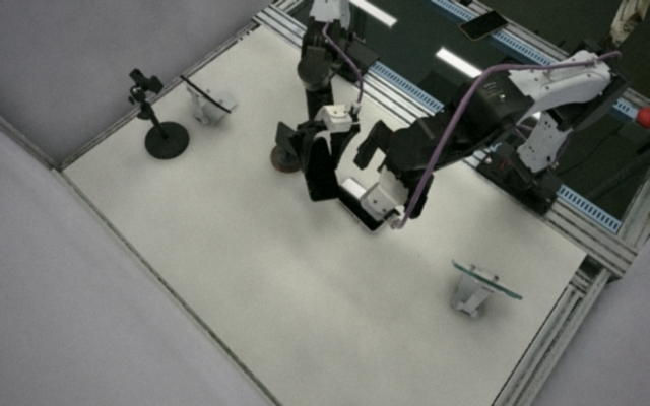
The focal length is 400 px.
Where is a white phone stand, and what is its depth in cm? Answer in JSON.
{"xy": [475, 289], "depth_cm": 89.8}
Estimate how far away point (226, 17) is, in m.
1.180
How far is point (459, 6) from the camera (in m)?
1.292
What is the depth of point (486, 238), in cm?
96.0
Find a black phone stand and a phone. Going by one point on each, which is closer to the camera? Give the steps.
Black phone stand: pixel (171, 133), depth ≈ 104.9 cm
Phone: pixel (486, 23), depth ≈ 124.8 cm
Depths: 104.9 < 124.8
Closer to the camera: black phone stand
